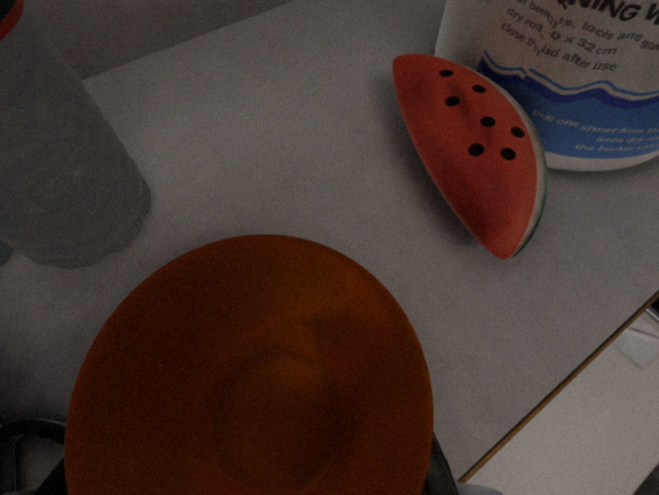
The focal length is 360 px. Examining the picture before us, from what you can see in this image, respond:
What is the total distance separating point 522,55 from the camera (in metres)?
0.176

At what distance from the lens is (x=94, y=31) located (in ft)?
0.734

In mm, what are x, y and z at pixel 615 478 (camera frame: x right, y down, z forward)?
(458, 371, 603)

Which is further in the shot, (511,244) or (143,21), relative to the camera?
(143,21)

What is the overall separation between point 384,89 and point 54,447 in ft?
0.863

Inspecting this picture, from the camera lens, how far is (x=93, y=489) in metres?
0.072

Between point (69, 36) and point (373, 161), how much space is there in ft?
0.674

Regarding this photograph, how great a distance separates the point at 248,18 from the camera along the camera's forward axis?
0.921 ft

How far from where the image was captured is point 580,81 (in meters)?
0.171

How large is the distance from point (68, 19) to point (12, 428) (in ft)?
0.739

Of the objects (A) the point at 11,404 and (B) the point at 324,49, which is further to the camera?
(B) the point at 324,49

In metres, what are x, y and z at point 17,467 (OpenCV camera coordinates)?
(-0.123, 0.087, 0.136)

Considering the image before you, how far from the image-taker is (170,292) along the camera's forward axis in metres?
0.098

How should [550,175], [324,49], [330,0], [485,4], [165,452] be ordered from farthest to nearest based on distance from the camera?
[330,0] > [324,49] > [550,175] > [485,4] > [165,452]

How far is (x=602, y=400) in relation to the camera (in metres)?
0.659

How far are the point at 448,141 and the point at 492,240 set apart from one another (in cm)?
5.1

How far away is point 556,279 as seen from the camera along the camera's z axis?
187 mm
